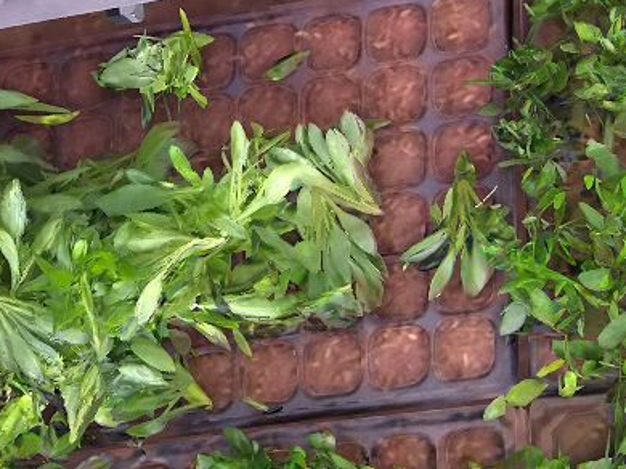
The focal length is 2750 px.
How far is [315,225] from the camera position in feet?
5.493

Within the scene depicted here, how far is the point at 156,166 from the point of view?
67.69 inches

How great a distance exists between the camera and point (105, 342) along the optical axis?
5.539 feet

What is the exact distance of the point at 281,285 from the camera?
5.492ft

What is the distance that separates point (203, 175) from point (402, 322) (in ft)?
0.492

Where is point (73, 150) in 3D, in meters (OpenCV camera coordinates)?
(-0.156, -0.055, 1.790)

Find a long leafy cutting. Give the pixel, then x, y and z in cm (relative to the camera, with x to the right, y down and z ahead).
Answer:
(321, 219), at (0.5, -0.9, 167.9)

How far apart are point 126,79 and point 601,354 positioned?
38.0cm

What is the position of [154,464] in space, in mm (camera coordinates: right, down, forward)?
(-98, 143, 1707)

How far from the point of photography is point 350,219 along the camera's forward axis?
167.2 cm

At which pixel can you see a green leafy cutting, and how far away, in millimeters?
(145, 383), 1671 millimeters

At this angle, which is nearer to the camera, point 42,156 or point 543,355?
point 543,355

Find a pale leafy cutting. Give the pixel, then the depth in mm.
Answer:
(16, 216), 1678 mm

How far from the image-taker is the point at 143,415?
1.719 m

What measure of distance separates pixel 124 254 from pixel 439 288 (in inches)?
7.90

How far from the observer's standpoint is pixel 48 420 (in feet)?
5.733

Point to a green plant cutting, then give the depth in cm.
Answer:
(483, 225), 165.6 cm

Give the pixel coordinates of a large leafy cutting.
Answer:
(31,320)

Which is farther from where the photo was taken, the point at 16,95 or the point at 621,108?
the point at 16,95

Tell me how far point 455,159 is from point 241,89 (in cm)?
15.5

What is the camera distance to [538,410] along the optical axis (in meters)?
1.620

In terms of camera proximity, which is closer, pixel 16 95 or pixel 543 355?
pixel 543 355
